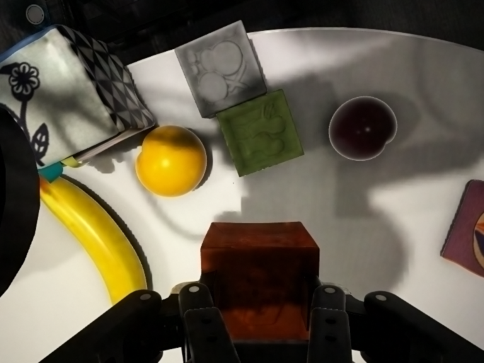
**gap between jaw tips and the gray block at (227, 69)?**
~148mm

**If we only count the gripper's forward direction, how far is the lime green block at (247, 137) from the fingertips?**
~88mm

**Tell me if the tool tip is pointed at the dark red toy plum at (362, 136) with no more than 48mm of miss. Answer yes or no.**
No

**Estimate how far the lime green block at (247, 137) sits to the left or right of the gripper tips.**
Left by 4mm

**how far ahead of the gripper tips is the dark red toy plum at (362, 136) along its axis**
~90mm

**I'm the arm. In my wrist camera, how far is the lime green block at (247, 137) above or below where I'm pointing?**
Up by 70mm

